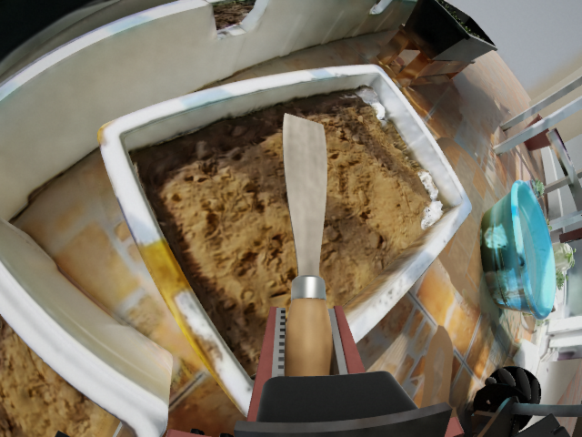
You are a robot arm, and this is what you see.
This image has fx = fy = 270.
Input: Along the viewing direction, how far away is the turquoise plastic tub at pixel (x=511, y=242)? Reply in plain English.
Output: I'd say 0.426 m.
Input: Ranking the spot at (x=2, y=191) and the black planter at pixel (x=467, y=43) by distance from the camera, which comes out farther? Reply in plain English.
Output: The black planter at pixel (x=467, y=43) lies farther out.
Input: Quick one: depth of the scraper knife at pixel (x=311, y=357)? Reply in plain English.
Output: 0.088 m, roughly.
Input: When you look at this photo, can you tell me which of the two, the spot at (x=184, y=270) or the spot at (x=123, y=90), is positioned farther away from the camera that took it? Reply in plain English.
Output: The spot at (x=123, y=90), I'd say.
Input: farther from camera: the spot at (x=286, y=350) than the spot at (x=240, y=236)? Return a boolean.
Output: False
Input: which of the spot at (x=303, y=13) and the spot at (x=181, y=240) does the camera see from farther away
Reply in plain English.
Output: That's the spot at (x=303, y=13).
Input: how far away is the spot at (x=184, y=270) from the turquoise plastic tub at pixel (x=511, y=242)
Reply in plain English.
Output: That's roughly 0.600 m.
